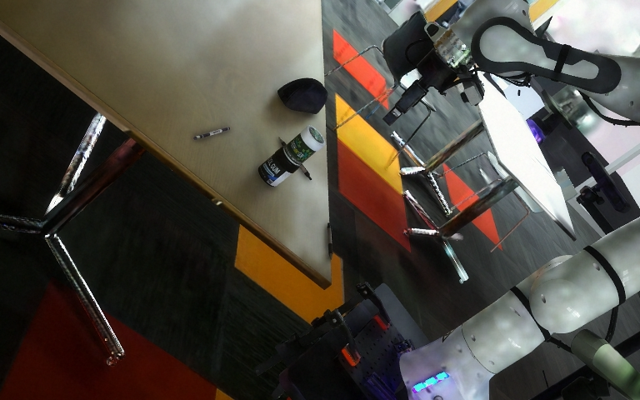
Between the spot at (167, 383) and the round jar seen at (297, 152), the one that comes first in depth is the round jar seen at (297, 152).
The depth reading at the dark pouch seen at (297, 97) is 2.25 m.
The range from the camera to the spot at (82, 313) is 2.24 m.
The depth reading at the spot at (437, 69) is 1.55 m.
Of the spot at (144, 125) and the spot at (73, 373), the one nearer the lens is the spot at (144, 125).
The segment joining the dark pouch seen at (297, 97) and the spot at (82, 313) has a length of 0.86 m.
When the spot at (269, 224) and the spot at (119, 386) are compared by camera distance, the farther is the spot at (119, 386).
